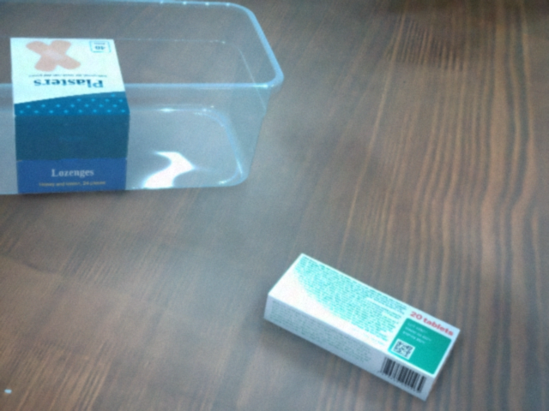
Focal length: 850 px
Q: Measure the white box located at (310,300) to point (411,325), straight line.
A: ~6.6 cm
Q: What's the camera's distance to the white box located at (310,300)?
A: ~54.7 cm
Q: How far does point (131,239) lie from the point of view of this shot?
A: ~60.2 cm
Q: Which object lies further away from the lens, point (363,151) or point (411,325)?
A: point (363,151)
Q: Which has more distance from the camera: point (422,173) or point (144,233)?
A: point (422,173)
Q: At what distance from the camera does point (205,338) appear?
A: ~54.1 cm
Q: Depth reading at point (272,149)?
A: ~71.5 cm
